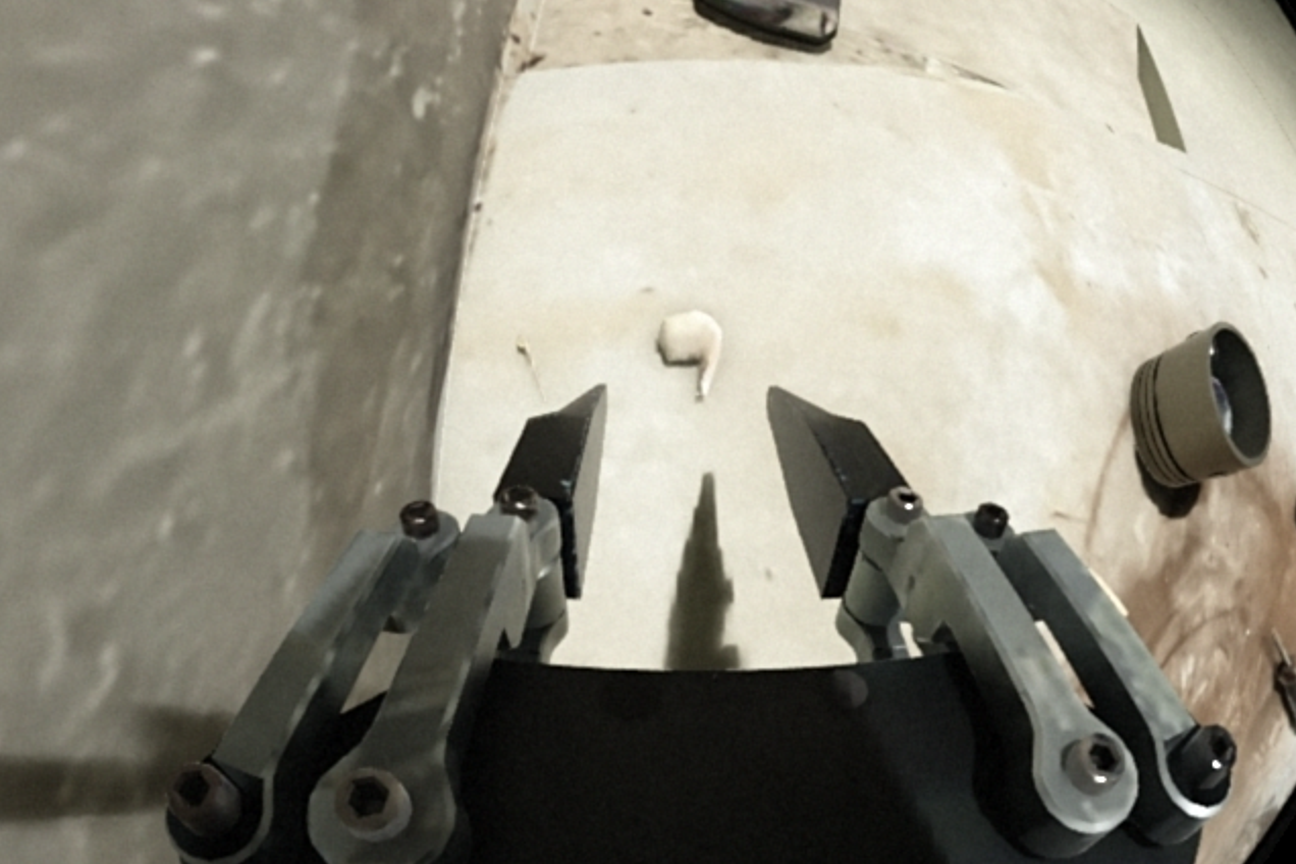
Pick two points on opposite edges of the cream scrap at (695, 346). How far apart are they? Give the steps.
Physical span ≈ 2.4 cm
Edge pixels: (670, 315), (715, 370)
Span in pixels = sqrt((715 - 670)^2 + (370 - 315)^2) = 71 px
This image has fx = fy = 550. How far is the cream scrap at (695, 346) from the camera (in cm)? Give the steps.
Distance from the camera = focal length * physical span / span in pixels = 550 * 2.4 / 71 = 18.6 cm
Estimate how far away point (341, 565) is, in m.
0.050
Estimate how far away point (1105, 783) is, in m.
0.021
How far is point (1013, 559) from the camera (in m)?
0.051
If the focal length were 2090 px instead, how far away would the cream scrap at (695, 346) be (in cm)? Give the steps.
Distance from the camera = focal length * physical span / span in pixels = 2090 * 2.4 / 71 = 70.6 cm
